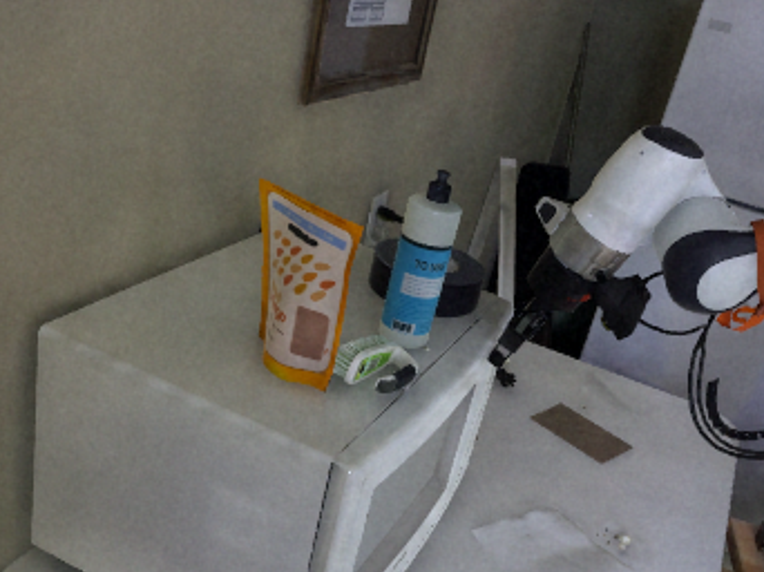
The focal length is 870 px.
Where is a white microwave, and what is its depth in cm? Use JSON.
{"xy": [206, 510], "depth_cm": 89.6}
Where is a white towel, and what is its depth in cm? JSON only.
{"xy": [528, 550], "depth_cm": 124.9}
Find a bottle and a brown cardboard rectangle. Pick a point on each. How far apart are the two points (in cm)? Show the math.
Bottle: at (418, 311), depth ≈ 101.8 cm
Brown cardboard rectangle: at (584, 439), depth ≈ 156.9 cm
Difference across the image ≈ 37.0 cm
Depth difference = 156.9 - 101.8 = 55.1 cm
Straight-line distance = √(difference across the image² + depth difference²) = √(37.0² + 55.1²) = 66.4 cm
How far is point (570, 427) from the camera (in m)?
1.595
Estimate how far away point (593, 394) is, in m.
1.739
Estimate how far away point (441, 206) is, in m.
0.970
